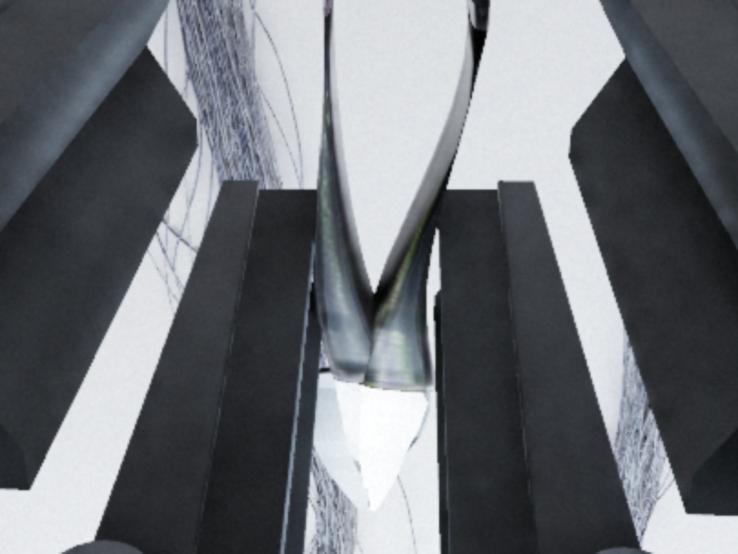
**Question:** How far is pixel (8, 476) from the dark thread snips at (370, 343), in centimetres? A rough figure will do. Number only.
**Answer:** 9

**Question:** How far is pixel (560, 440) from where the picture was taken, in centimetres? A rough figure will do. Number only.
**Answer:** 10

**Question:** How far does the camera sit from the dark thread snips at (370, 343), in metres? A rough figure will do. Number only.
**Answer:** 0.15

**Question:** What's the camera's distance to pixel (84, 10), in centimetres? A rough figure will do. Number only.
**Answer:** 8

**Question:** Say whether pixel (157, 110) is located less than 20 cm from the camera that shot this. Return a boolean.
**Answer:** true

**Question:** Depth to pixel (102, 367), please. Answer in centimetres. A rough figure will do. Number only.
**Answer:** 31

